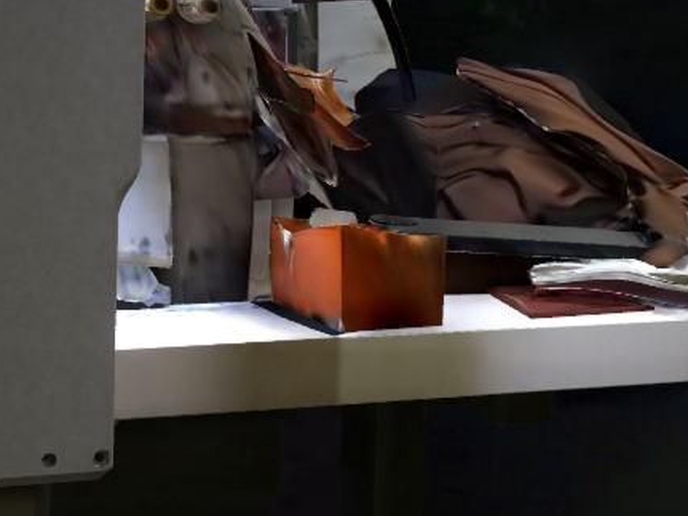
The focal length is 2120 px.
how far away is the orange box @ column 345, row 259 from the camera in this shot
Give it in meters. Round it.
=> 1.2
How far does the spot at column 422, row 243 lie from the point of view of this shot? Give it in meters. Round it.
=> 1.2
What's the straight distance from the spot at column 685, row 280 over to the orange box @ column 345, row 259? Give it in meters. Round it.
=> 0.2
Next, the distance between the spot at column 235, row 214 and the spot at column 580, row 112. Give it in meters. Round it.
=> 0.3
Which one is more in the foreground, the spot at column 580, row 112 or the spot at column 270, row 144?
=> spot at column 270, row 144
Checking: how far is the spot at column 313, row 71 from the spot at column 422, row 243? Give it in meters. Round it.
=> 0.4
